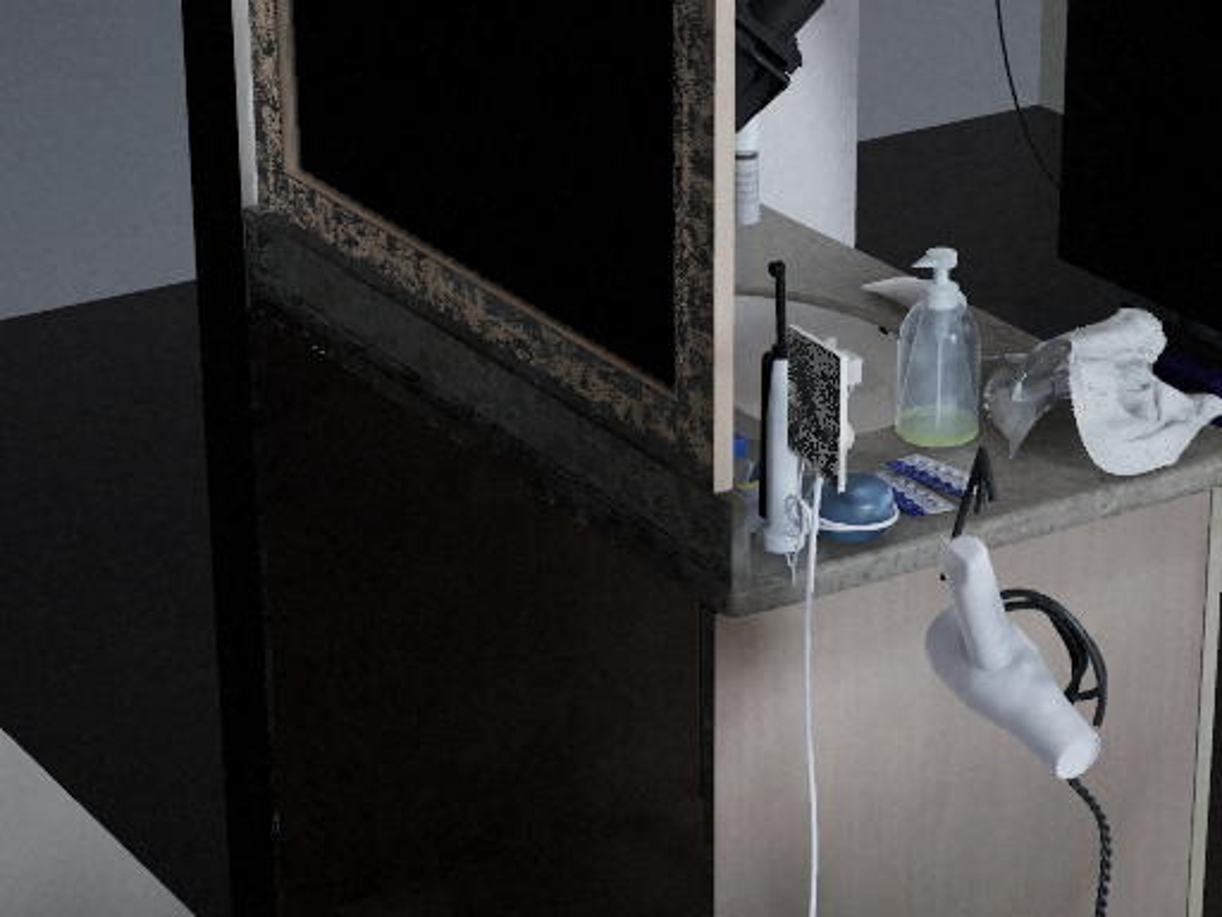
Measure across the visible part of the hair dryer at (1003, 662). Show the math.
Actual size ≈ 7.5 cm
Endpoints: (952, 693), (1035, 644)
Size in pixels = √((1035 - 952)² + (693 - 644)²) = 96 px
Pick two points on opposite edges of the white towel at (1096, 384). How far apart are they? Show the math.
Actual size ≈ 13.9 cm
Endpoints: (1077, 329), (1127, 474)
Size in pixels = √((1127 - 1077)² + (474 - 329)²) = 153 px
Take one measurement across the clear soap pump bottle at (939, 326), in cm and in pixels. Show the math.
Actual size ≈ 18.1 cm
Endpoints: (935, 446), (943, 248)
Size in pixels = √((943 - 935)² + (446 - 248)²) = 198 px
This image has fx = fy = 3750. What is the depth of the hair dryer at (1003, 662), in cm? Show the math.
Depth = focal length × actual size / size in pixels = 3750 × 7.5 / 96 = 293.0 cm
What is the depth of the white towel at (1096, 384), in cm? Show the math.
Depth = focal length × actual size / size in pixels = 3750 × 13.9 / 153 = 340.7 cm
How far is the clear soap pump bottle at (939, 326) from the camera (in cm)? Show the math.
Depth = focal length × actual size / size in pixels = 3750 × 18.1 / 198 = 342.8 cm
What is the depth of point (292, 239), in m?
3.766
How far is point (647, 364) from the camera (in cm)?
317.6
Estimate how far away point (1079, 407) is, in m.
3.334
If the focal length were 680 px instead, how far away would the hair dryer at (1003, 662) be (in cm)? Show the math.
Depth = focal length × actual size / size in pixels = 680 × 7.5 / 96 = 53.1 cm
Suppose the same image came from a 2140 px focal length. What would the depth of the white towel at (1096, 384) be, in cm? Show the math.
Depth = focal length × actual size / size in pixels = 2140 × 13.9 / 153 = 194.4 cm
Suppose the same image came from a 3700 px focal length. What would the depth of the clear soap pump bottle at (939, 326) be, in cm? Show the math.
Depth = focal length × actual size / size in pixels = 3700 × 18.1 / 198 = 338.2 cm
